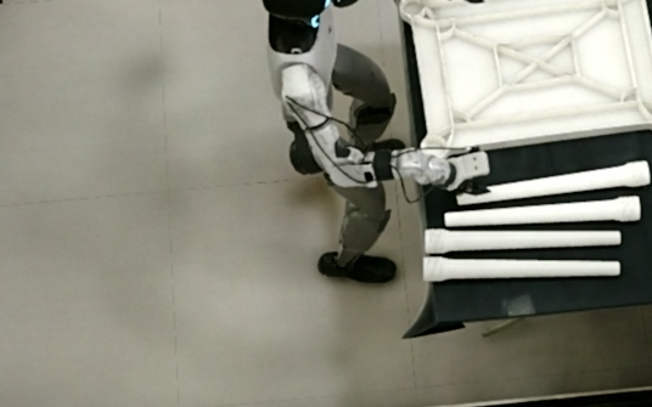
Q: Which is more close to camera, the spot at pixel 23,254 or the spot at pixel 611,267?
A: the spot at pixel 611,267
Q: If I drew a straight line from the spot at pixel 331,174 to the white table leg located at 634,171, how long would it be?
A: around 0.68 m
Q: Distance between the spot at pixel 572,297 and the spot at pixel 331,156 please
A: around 0.62 m
Q: Which is farther from the spot the photo was taken from, the spot at pixel 331,156 or the spot at pixel 57,295?
A: the spot at pixel 57,295
